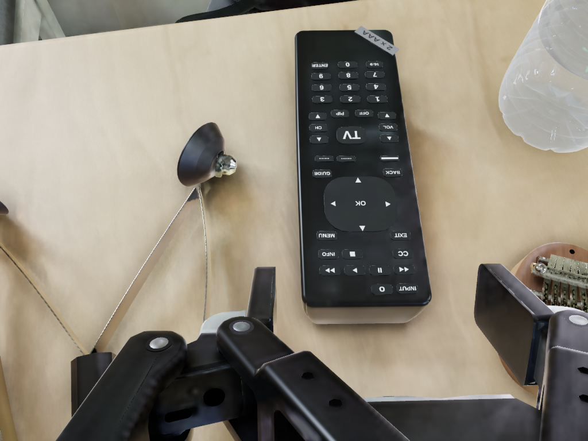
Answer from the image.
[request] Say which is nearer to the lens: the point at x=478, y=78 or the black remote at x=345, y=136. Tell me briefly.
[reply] The black remote at x=345, y=136.
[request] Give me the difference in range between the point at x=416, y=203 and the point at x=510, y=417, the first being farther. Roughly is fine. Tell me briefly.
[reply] About 14 cm.
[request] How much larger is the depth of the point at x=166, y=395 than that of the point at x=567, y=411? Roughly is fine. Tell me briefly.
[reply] Roughly 3 cm.
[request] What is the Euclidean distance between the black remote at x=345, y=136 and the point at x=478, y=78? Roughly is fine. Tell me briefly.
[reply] Around 11 cm, point to point.
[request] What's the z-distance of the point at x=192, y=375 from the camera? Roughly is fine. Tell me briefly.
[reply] Somewhere near 11 cm.
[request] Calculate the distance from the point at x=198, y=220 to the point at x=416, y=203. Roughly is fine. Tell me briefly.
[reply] Best guess: 11 cm.
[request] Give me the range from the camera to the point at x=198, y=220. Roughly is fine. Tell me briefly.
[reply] 25 cm.
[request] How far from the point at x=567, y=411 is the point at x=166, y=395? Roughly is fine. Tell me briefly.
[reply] Looks like 8 cm.
